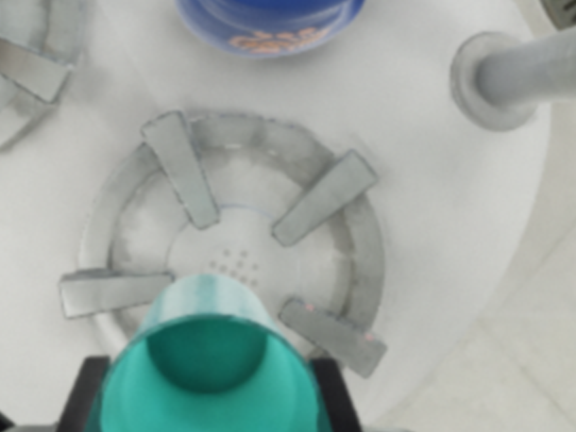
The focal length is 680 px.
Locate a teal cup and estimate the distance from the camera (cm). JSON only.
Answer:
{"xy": [226, 418], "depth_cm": 18.5}

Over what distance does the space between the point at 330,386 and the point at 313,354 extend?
15.7cm

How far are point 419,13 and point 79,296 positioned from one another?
188 mm

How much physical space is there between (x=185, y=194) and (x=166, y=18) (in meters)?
0.078

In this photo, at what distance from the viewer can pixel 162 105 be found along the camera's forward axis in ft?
0.917

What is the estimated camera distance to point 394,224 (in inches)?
11.65

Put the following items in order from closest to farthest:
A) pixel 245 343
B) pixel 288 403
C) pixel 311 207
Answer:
1. pixel 288 403
2. pixel 245 343
3. pixel 311 207

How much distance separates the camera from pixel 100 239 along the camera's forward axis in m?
0.272

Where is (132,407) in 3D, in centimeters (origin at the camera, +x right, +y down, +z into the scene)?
(-3.9, 4.8, 16.2)

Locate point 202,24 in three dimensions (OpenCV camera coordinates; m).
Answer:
(-0.029, -0.068, 0.230)

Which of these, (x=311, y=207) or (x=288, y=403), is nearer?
(x=288, y=403)

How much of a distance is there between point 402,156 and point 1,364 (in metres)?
0.204

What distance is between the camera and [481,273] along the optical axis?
11.93 inches

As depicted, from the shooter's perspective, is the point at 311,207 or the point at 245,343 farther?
the point at 311,207

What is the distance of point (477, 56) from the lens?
0.944 feet

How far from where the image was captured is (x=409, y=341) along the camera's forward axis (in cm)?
30.3

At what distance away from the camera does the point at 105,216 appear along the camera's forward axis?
0.271 metres

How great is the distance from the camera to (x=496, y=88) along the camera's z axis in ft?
0.882
